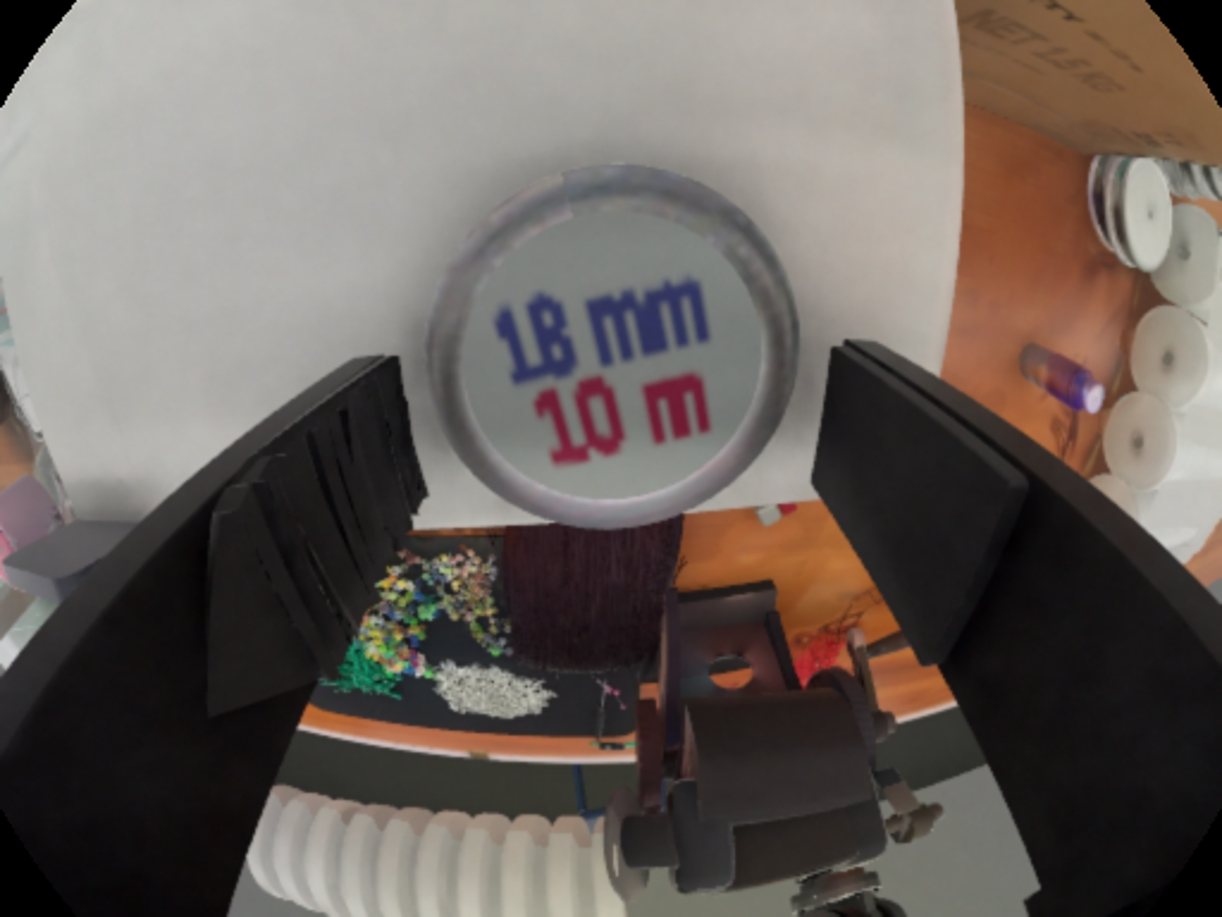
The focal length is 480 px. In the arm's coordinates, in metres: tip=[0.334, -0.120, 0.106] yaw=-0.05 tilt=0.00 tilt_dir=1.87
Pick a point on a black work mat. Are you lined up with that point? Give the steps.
Black work mat: pixel (447, 638)
Spot straight below the gripper: (616, 392)
Gap right in the image ≈ -0.113 m
Gap up in the image ≈ -0.203 m
Image right, in the arm's axes = (cos(yaw), sin(yaw)) = (cos(-0.05), sin(-0.05)) = (0.999, -0.050)
Image up, in the arm's axes = (-sin(yaw), cos(yaw)) = (0.050, 0.999)
Move = gap right * image right + gap up * image up = -0.113 * (0.999, -0.050) + (-0.203) * (0.050, 0.999) = (-0.123, -0.197) m
Target = tip + move = (0.334, -0.120) + (-0.123, -0.197) = (0.211, -0.317) m
Distance to move = sqrt((-0.123)^2 + (-0.197)^2) = 0.232 m
Lined up (within 0.02 m)? 0.232 >= 0.02, so no
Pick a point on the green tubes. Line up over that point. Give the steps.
Green tubes: pixel (361, 669)
Spot straight below the gripper: (616, 392)
Gap right in the image ≈ -0.190 m
Gap up in the image ≈ -0.239 m
Image right, in the arm's axes = (cos(yaw), sin(yaw)) = (cos(-0.05), sin(-0.05)) = (0.999, -0.050)
Image up, in the arm's axes = (-sin(yaw), cos(yaw)) = (0.050, 0.999)
Move = gap right * image right + gap up * image up = -0.190 * (0.999, -0.050) + (-0.239) * (0.050, 0.999) = (-0.202, -0.229) m
Target = tip + move = (0.334, -0.120) + (-0.202, -0.229) = (0.132, -0.349) m
Distance to move = sqrt((-0.202)^2 + (-0.229)^2) = 0.305 m
Lined up before the move (within 0.02 m)? 0.305 >= 0.02, so no
